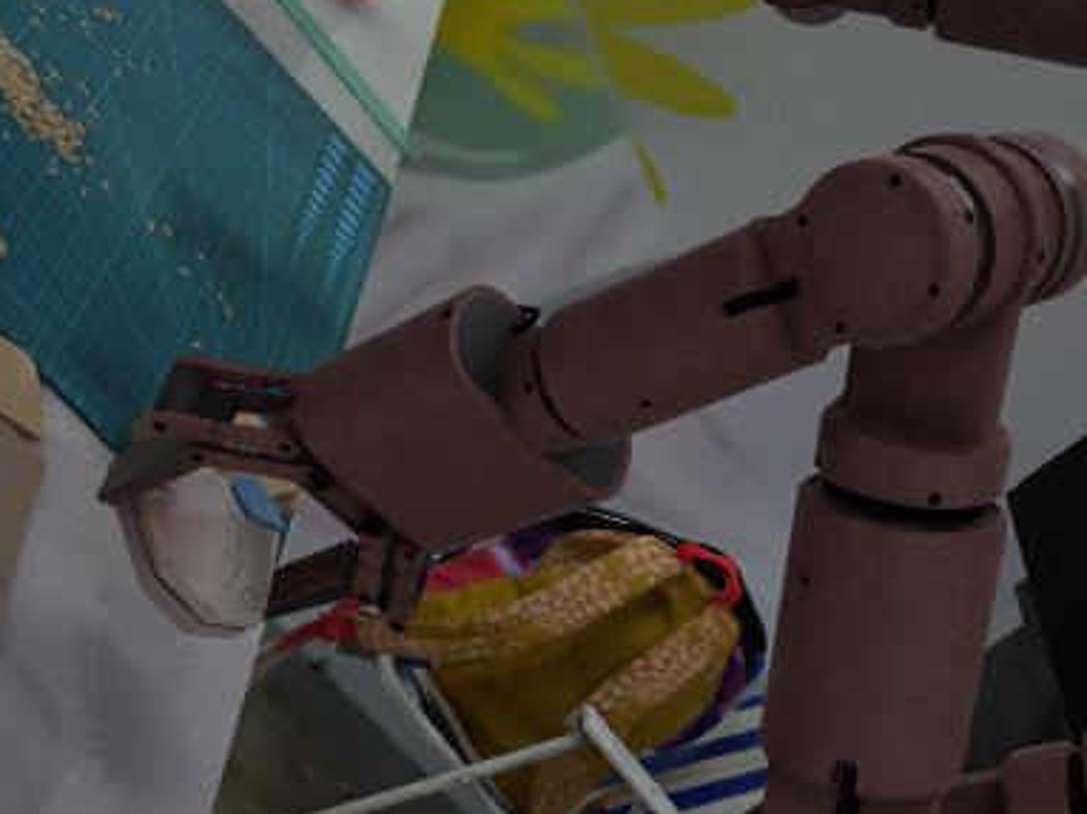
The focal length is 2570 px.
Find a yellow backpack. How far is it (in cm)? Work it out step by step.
Location: (610, 601)
Edges: (264, 652), (739, 634)
Size in pixels = √((739 − 264)² + (652 − 634)²) = 475 px
True size ≈ 57.5 cm
Depth = focal length × true size ÷ size in pixels = 2570 × 57.5 ÷ 475 = 311.1 cm
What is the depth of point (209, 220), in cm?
138.9
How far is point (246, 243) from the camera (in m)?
1.41
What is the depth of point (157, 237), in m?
1.32
